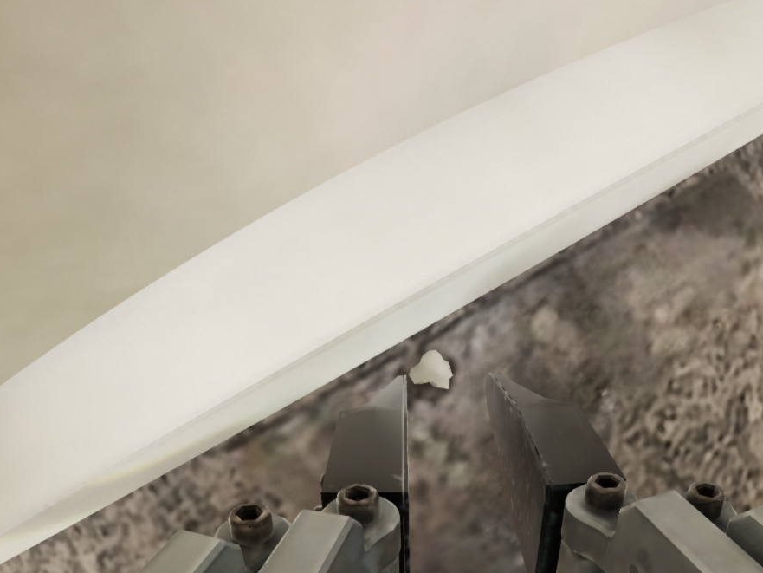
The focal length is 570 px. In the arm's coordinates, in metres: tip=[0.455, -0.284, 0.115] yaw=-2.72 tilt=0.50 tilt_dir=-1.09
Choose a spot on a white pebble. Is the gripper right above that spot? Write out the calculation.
White pebble: pixel (428, 366)
Spot straight below the gripper: (443, 393)
Gap right in the picture ≈ -0.004 m
Gap up in the picture ≈ 0.007 m
Picture right, in the arm's axes = (cos(yaw), sin(yaw)) = (cos(-2.72), sin(-2.72)) = (-0.912, -0.409)
Picture up, in the arm's axes = (-sin(yaw), cos(yaw)) = (0.409, -0.912)
Move = gap right × picture right + gap up × picture up = -0.004 × (-0.912, -0.409) + 0.007 × (0.409, -0.912) = (0.007, -0.005) m
New position = tip + move = (0.455, -0.284) + (0.007, -0.005) = (0.462, -0.289) m
Length of the move = √(0.007² + (-0.005)²) = 0.009 m
Lined up (within 0.02 m)? 0.009 < 0.02, so yes
